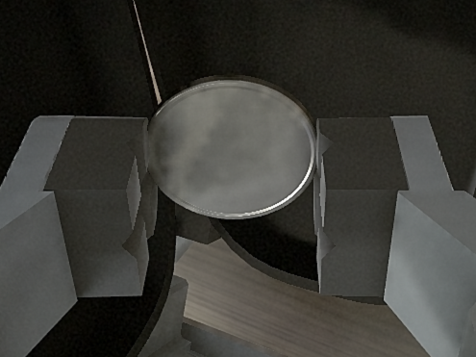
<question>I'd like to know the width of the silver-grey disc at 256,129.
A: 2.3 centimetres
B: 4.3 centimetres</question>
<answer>A</answer>
